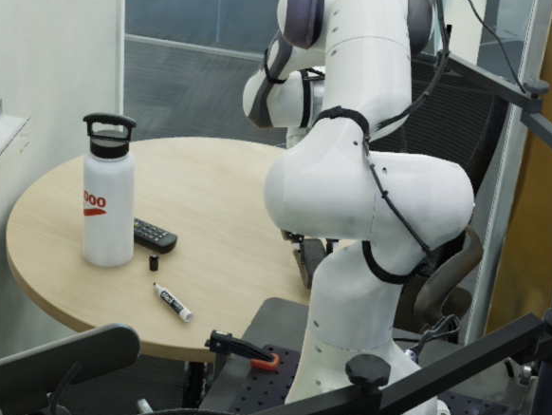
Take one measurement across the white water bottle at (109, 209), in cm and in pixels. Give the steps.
Real span ≈ 8.9 cm
Endpoints: (83, 209), (134, 209)
Span in the image = 134 − 83 = 51 px
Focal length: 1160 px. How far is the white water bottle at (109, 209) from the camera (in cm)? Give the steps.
Depth = focal length × real span / span in the image = 1160 × 8.9 / 51 = 202.4 cm
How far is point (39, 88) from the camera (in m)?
2.343
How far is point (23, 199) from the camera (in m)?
2.263
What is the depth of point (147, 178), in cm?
237.9
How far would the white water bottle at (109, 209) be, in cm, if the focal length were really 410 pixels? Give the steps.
Depth = focal length × real span / span in the image = 410 × 8.9 / 51 = 71.5 cm
